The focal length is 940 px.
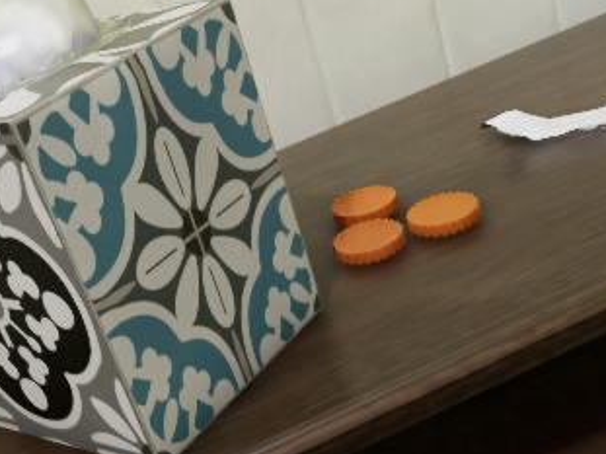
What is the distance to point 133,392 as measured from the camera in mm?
301

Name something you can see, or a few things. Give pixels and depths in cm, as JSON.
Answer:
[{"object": "patterned tissue box", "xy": [61, 178], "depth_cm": 27.5}, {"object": "orange disc", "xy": [349, 248], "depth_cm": 41.6}]

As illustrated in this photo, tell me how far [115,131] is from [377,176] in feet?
0.741

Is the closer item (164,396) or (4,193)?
(4,193)

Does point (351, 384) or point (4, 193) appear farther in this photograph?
point (351, 384)

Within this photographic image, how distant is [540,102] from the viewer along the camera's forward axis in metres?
0.526

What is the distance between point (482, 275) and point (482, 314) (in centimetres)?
2.9

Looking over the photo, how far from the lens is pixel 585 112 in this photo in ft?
1.599

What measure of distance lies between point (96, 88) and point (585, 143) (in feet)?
0.864

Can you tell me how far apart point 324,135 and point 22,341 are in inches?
11.57

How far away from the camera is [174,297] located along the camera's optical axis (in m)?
0.315

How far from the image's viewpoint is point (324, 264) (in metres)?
0.423

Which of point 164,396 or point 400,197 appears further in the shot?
point 400,197

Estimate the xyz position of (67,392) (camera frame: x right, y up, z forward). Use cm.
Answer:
(-8.3, -5.8, 32.2)

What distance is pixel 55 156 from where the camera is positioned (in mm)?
274

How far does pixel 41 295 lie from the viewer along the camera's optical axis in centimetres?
29.8

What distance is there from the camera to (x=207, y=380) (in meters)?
0.330

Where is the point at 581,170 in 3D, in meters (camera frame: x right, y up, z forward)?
(0.124, 0.025, 0.437)
